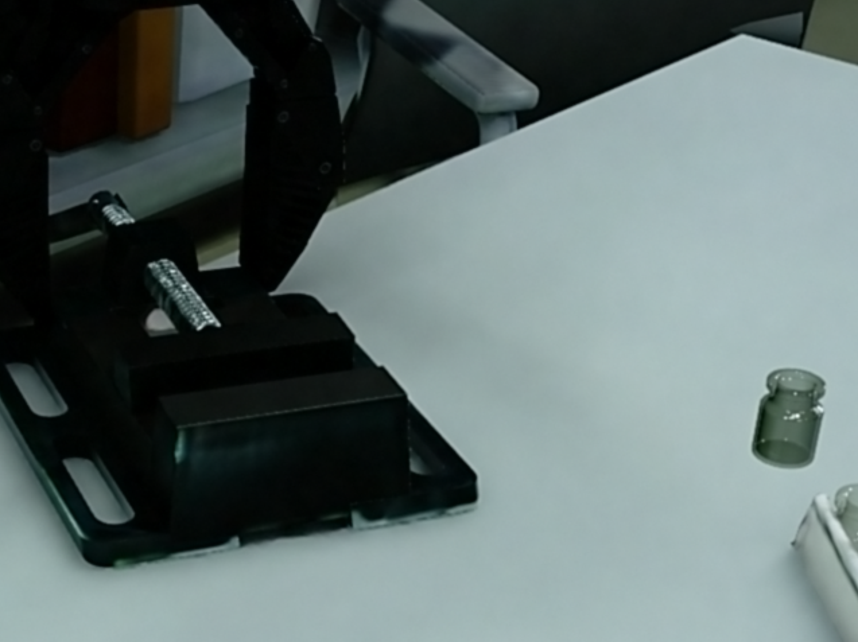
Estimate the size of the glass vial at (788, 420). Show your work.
True size ≈ 3.5 cm
Edges: (779, 468), (799, 368)
Size in the image = √((799 − 779)² + (468 − 368)²) = 102 px
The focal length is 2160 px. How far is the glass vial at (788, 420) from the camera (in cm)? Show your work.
Distance from the camera = focal length × true size / size in the image = 2160 × 3.5 / 102 = 74.1 cm
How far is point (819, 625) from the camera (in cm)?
65.8
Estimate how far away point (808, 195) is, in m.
0.953
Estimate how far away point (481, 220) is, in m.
0.920
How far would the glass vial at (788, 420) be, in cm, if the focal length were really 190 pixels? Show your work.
Distance from the camera = focal length × true size / size in the image = 190 × 3.5 / 102 = 6.5 cm
